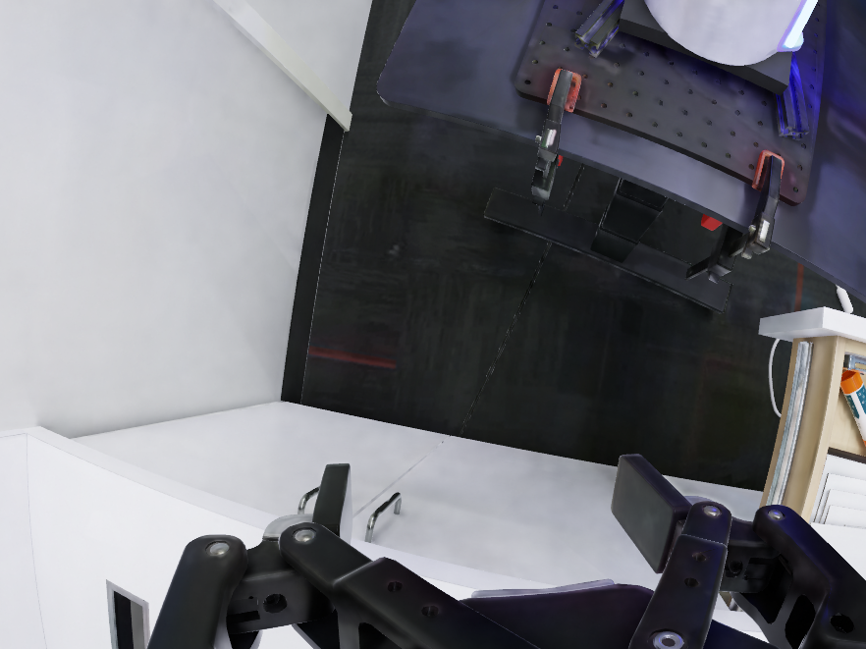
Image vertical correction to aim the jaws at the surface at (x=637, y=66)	Up.
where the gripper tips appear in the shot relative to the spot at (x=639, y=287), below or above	Below.
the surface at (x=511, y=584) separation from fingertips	28 cm.
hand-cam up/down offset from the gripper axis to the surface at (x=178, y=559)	Down 23 cm.
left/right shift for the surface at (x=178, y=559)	Left 25 cm.
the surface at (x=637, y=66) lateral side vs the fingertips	Right.
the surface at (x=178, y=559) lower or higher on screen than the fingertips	Lower.
